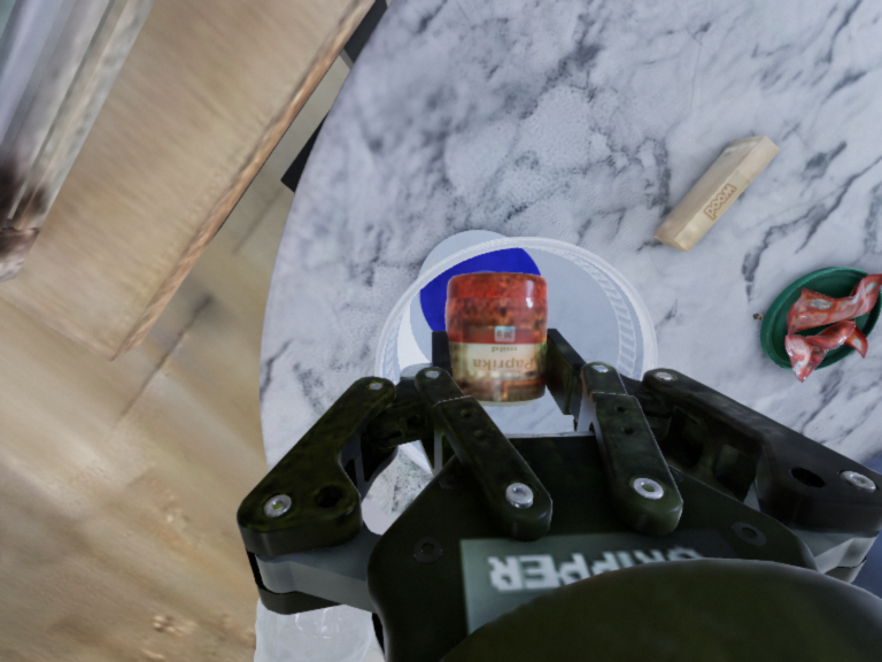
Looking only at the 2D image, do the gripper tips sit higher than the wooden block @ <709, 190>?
No.
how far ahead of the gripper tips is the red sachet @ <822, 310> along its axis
I'd say 9.6 centimeters.
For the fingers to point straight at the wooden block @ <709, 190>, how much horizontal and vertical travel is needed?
Go 15.4 centimeters to the right and 6.5 centimeters up.
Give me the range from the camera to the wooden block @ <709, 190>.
Close to 24.0 centimeters.
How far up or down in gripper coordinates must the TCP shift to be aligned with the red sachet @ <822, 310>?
The gripper's vertical error to the red sachet @ <822, 310>, expressed in its own frame, is 2.0 centimeters down.
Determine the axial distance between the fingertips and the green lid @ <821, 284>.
That'd be 10.5 centimeters.
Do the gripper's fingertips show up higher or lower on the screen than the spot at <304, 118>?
In the picture, the gripper's fingertips appear lower than the spot at <304, 118>.
